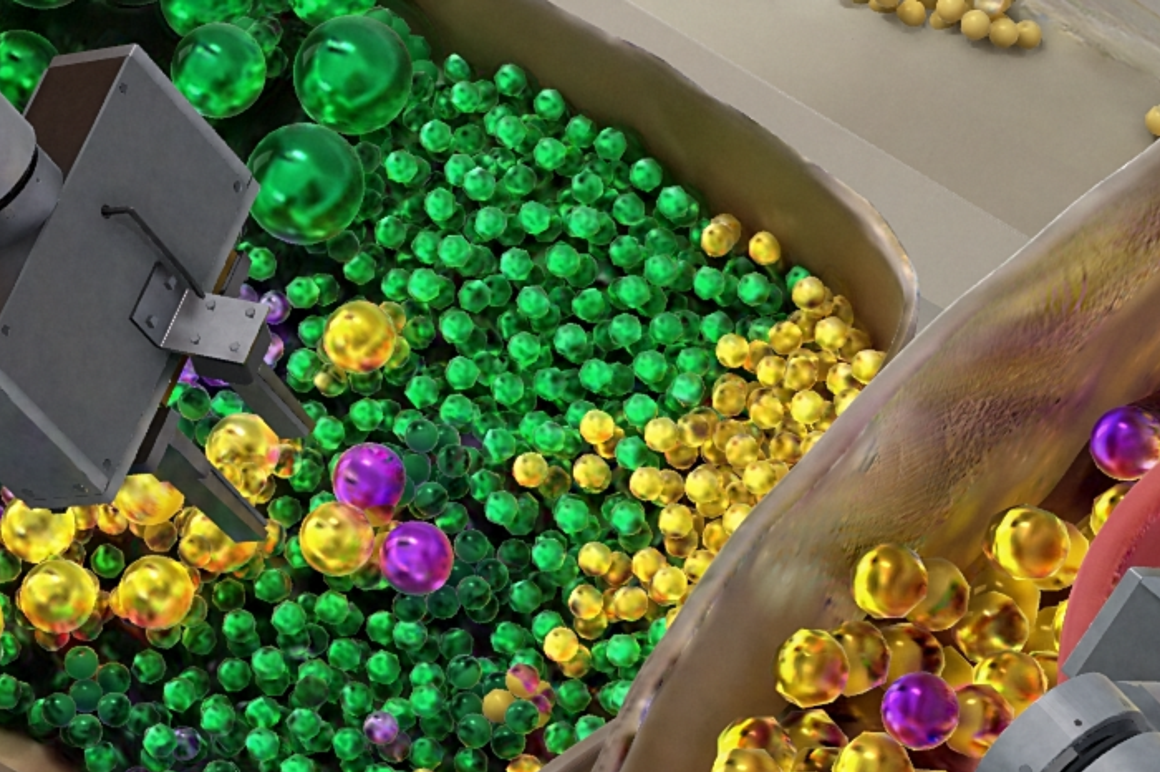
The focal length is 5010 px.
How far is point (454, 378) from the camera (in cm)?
204.2
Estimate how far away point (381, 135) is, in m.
2.11
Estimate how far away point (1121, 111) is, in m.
2.30
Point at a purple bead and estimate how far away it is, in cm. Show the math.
Position in the image: (411, 564)
Edge pixels: (379, 559), (454, 559)
Size in pixels = 454 − 379 = 75 px
Real size ≈ 3.0 cm
Depth = focal length × real size ÷ size in pixels = 5010 × 3.0 ÷ 75 = 200.4 cm
